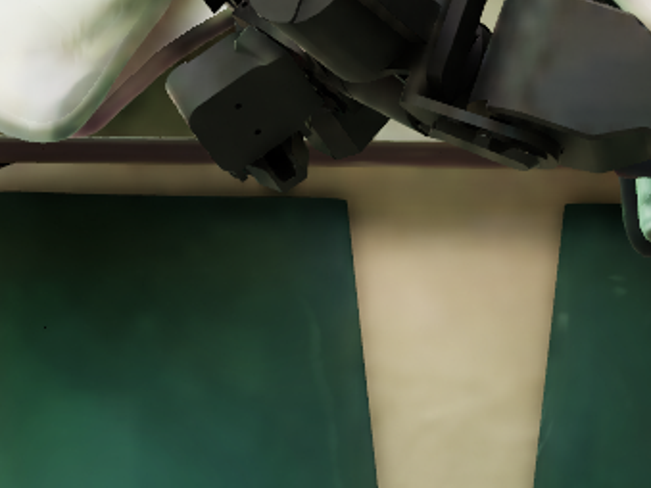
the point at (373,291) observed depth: 2.1 metres
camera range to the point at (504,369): 2.1 metres
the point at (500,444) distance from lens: 2.1 metres
